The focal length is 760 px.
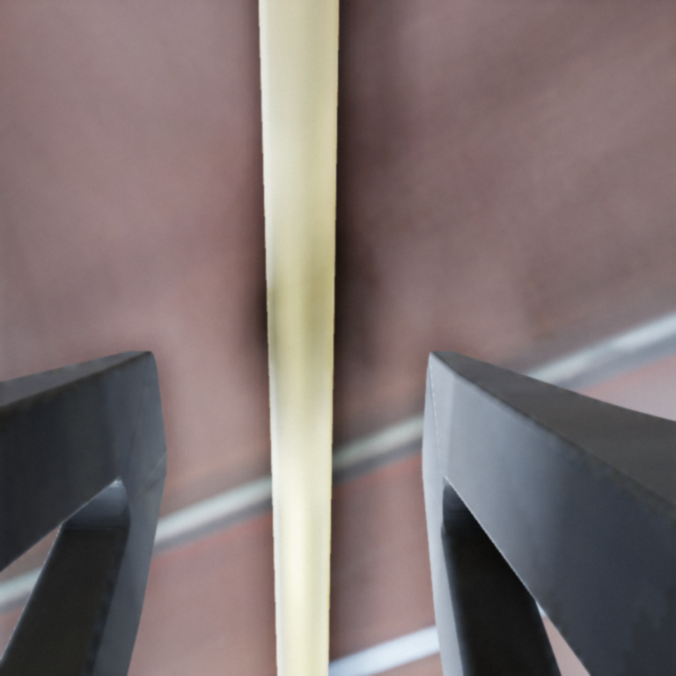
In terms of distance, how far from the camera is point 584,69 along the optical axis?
0.233 feet

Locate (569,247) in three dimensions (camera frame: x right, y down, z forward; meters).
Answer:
(0.024, -0.009, 0.079)

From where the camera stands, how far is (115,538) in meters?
0.066

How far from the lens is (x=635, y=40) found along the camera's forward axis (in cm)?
7.0

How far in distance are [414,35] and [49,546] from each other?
0.075 metres

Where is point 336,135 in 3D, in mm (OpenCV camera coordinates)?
(0, -19, 71)

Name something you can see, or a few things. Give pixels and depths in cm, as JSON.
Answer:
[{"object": "yellow rod", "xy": [306, 403], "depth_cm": 8.2}]

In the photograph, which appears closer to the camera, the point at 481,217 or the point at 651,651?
the point at 651,651

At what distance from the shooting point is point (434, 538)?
7.2 cm

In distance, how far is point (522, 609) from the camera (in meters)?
0.062

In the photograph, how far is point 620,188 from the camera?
76 mm

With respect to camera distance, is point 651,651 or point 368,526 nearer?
point 651,651

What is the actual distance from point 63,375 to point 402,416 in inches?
1.67

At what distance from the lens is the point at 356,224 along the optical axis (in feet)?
0.256

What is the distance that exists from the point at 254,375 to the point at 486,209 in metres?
0.031

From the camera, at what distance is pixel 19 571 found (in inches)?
3.90

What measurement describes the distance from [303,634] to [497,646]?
0.143 feet
